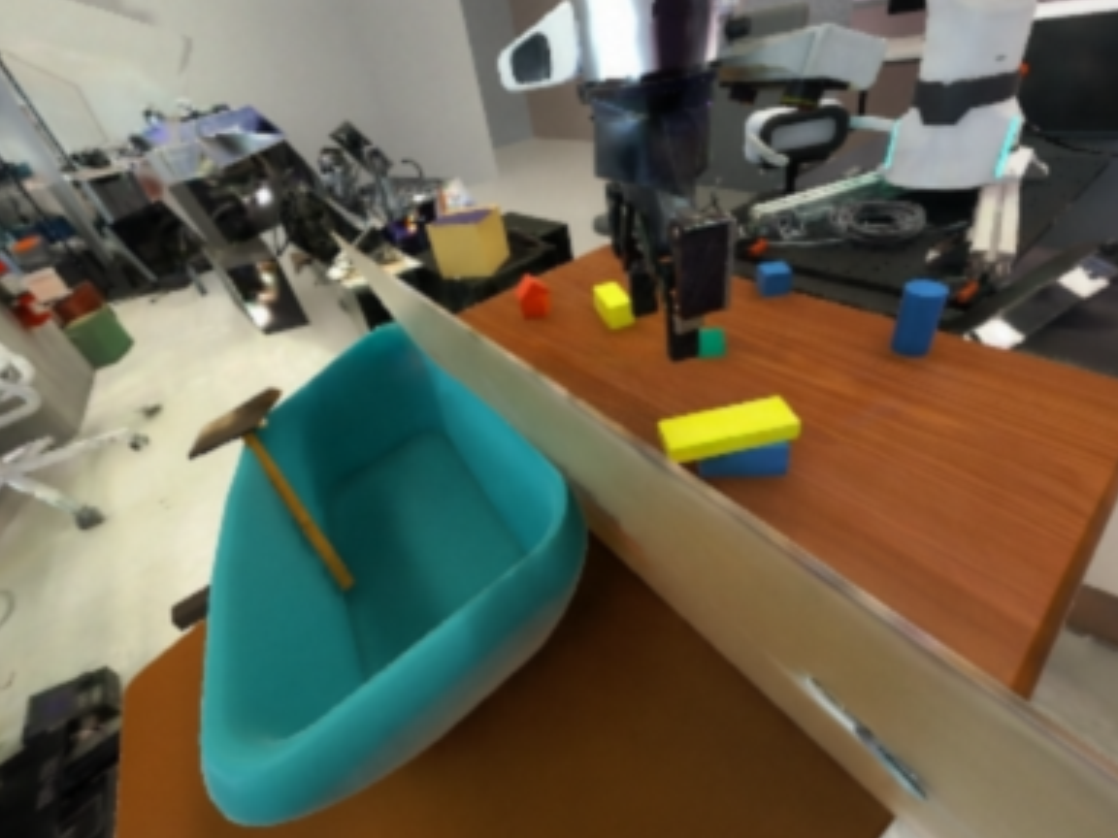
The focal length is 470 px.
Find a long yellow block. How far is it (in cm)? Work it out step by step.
Pixel: (749, 420)
Endpoints: (661, 443), (794, 415)
Size in the image = sqrt((794 - 661)^2 + (443 - 415)^2) = 136 px
Real size ≈ 9.3 cm
Distance from the camera = focal length * real size / size in the image = 470 * 9.3 / 136 = 32.1 cm
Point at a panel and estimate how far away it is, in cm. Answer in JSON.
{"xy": [982, 740], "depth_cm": 11.2}
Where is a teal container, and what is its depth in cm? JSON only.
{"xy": [388, 644], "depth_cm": 41.9}
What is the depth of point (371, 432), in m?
0.61
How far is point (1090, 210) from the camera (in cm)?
68.2
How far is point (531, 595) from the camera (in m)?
0.28
